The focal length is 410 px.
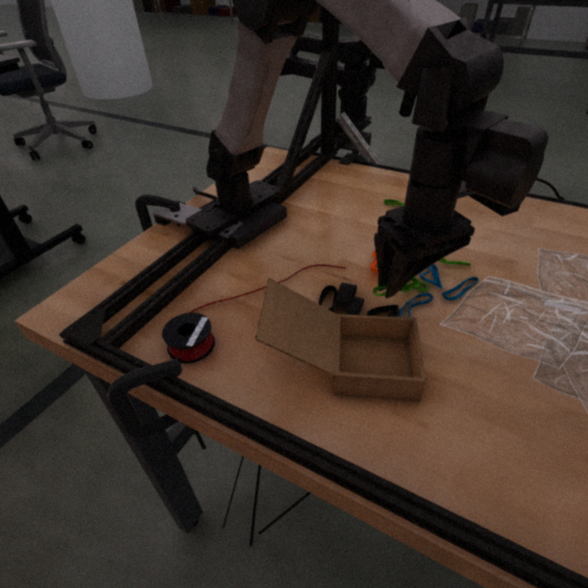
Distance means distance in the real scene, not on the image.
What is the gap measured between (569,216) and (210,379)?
0.751m

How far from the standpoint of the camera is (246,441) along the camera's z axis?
46.3 centimetres

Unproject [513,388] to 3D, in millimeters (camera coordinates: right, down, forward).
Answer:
(274, 119, 506)

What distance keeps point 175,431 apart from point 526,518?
0.800 metres

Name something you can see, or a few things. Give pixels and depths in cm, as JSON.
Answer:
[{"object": "clear plastic bag", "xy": [503, 312], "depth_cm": 57.2}, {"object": "black rubber band", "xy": [348, 289], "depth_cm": 61.6}, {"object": "brown cardboard box", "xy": [349, 348], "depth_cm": 55.8}]

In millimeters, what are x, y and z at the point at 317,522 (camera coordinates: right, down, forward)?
(71, 687, 1216)

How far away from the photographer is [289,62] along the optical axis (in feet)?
3.754

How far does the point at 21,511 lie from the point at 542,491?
147.4 cm

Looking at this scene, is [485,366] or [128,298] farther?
[128,298]

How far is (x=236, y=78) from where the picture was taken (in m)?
0.580

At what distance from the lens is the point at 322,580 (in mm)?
1106

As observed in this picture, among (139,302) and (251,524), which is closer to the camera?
(139,302)

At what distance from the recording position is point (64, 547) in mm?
1188

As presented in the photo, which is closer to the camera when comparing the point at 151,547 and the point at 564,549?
the point at 564,549

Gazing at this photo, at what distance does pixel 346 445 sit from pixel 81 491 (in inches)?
48.06

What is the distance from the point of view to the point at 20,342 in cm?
180.6

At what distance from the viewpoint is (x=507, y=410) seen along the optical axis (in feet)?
1.584

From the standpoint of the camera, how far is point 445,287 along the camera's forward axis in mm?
653
